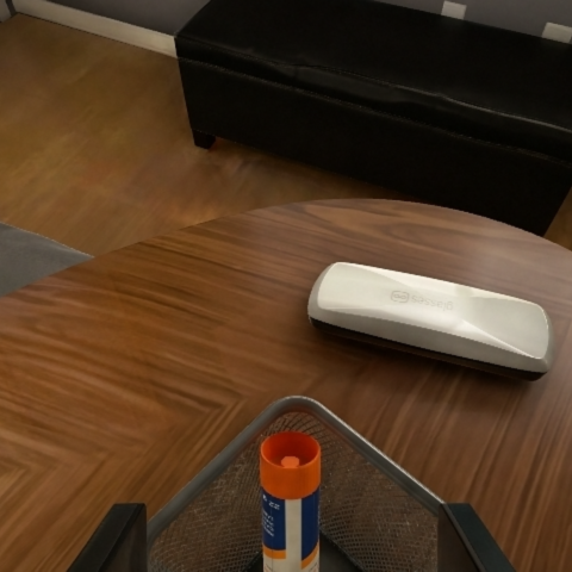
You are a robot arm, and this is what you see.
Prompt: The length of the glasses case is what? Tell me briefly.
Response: Approximately 162 mm.

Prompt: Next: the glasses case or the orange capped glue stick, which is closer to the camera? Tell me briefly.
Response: The orange capped glue stick is the nearer one.

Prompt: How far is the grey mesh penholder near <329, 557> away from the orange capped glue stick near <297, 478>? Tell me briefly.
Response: Straight line: 101 mm.

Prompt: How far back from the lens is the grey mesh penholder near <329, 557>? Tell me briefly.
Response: Close to 305 mm.

